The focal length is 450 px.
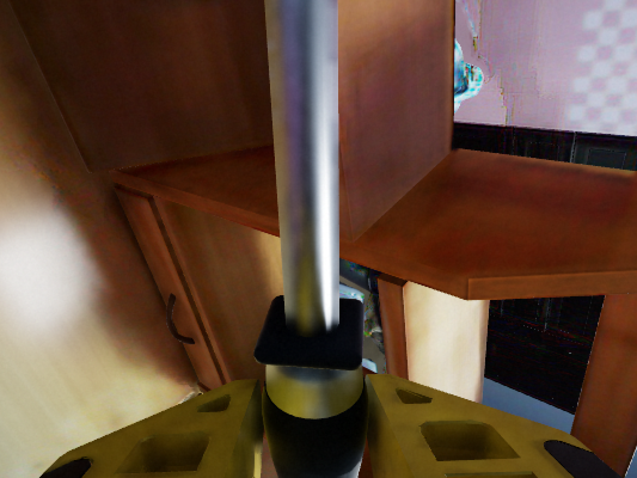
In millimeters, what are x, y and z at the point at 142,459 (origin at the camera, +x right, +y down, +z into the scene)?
(-27, 34, 68)

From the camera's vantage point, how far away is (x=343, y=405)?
0.08m

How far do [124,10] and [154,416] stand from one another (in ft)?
1.04

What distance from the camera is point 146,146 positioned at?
36.2 cm

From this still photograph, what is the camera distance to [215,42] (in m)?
0.32

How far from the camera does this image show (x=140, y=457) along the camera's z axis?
0.07 metres

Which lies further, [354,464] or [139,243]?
[139,243]

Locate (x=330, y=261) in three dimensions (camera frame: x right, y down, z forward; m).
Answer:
(0.002, 0.004, 0.074)

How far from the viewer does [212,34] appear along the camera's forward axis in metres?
0.32

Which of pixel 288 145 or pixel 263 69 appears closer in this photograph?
pixel 288 145

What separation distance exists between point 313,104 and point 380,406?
5.1 centimetres

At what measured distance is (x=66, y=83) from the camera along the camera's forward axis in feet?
1.09

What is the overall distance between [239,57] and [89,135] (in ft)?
0.46

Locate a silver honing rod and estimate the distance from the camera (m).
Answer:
(318, 320), 0.078 m

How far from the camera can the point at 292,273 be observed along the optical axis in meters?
0.07

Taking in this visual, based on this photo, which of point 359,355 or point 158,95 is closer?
point 359,355

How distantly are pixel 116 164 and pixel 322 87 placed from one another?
13.95 inches

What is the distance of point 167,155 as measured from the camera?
367 mm
